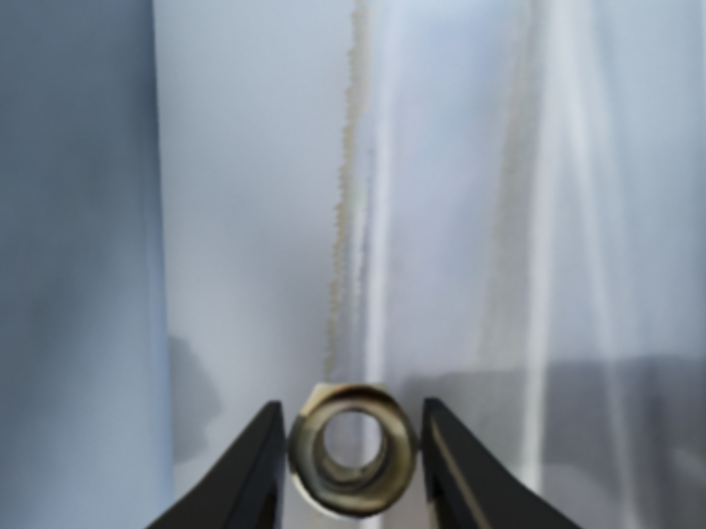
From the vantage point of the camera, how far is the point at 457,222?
14.9 cm

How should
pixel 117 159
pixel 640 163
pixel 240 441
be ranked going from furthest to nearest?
pixel 640 163 > pixel 117 159 > pixel 240 441

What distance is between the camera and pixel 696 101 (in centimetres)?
15.4

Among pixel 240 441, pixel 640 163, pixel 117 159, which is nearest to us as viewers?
pixel 240 441

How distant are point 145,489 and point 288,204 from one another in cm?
8.6

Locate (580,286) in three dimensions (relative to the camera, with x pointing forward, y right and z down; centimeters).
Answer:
(14.7, 6.5, 0.7)

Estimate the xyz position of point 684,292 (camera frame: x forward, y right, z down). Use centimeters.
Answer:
(14.7, 9.5, 0.8)

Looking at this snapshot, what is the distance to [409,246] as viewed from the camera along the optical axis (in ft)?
0.487

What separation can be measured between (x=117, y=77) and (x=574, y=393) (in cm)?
15.1

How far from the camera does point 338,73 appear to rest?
0.506 feet

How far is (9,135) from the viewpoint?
97mm

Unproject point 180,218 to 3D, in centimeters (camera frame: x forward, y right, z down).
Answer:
(14.9, -5.0, -1.3)

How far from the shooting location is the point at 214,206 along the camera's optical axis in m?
0.149

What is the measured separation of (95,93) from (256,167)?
45mm

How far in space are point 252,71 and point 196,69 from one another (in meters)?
0.017

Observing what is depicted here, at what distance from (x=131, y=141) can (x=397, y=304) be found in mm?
85

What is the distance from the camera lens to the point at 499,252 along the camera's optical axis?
14.8cm

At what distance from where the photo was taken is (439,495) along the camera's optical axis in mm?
94

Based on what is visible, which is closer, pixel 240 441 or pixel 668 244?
pixel 240 441

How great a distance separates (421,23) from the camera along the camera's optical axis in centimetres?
15.6

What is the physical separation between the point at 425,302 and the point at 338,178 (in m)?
0.044

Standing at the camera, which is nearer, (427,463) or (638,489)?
(427,463)

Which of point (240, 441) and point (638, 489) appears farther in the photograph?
point (638, 489)
